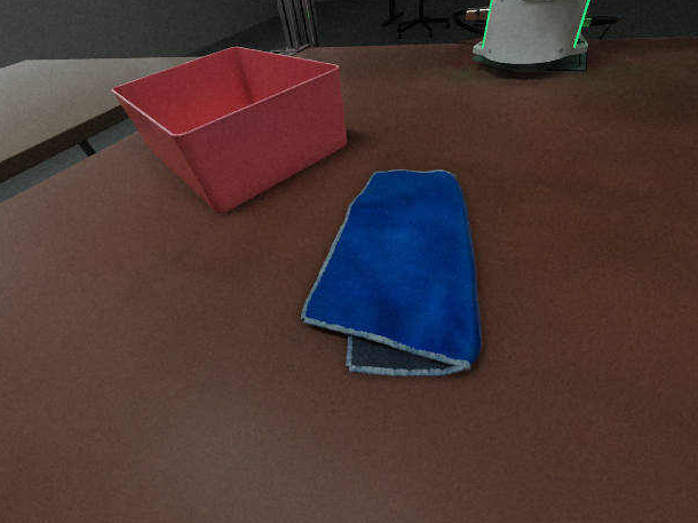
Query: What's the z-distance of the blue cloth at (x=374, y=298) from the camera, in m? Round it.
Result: The depth of the blue cloth at (x=374, y=298) is 0.27 m.
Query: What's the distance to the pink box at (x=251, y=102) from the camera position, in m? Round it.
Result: The camera is separated from the pink box at (x=251, y=102) by 0.66 m.
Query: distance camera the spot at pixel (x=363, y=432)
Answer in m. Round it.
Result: Relative to the camera, the spot at pixel (x=363, y=432) sits at a depth of 0.21 m.
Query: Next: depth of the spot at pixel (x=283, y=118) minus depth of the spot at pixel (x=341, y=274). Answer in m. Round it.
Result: The extra depth of the spot at pixel (x=283, y=118) over the spot at pixel (x=341, y=274) is 0.10 m.
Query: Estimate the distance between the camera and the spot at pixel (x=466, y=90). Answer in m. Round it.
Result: The spot at pixel (x=466, y=90) lies at roughly 0.58 m from the camera.
